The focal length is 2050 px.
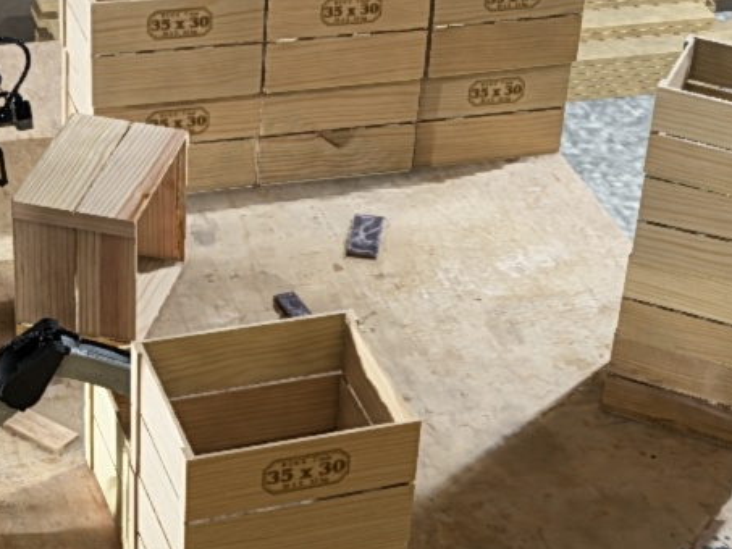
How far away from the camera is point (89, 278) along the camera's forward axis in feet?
12.344

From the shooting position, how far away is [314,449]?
9.549ft

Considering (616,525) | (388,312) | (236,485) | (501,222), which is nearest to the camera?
(236,485)

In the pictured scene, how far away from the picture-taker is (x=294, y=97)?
4.298m

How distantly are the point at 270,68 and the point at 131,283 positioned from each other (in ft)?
2.257

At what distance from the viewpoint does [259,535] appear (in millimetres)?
2961

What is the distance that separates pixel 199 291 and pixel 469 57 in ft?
2.666

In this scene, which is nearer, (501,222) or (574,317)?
(574,317)

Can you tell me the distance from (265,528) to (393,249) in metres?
1.339

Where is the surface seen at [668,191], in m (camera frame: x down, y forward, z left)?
(-0.143, 3.502, -0.519)

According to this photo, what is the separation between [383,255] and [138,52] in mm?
638

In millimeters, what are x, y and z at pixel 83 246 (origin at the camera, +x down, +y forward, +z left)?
(-50, 3727, 509)

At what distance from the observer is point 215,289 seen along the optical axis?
404.3 centimetres

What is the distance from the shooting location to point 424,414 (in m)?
3.743

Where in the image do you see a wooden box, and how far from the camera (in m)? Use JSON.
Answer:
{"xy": [94, 225], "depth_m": 3.690}

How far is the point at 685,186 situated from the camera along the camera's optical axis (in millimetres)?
3487

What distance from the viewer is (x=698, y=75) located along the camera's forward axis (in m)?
3.624

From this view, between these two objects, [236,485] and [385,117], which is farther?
[385,117]
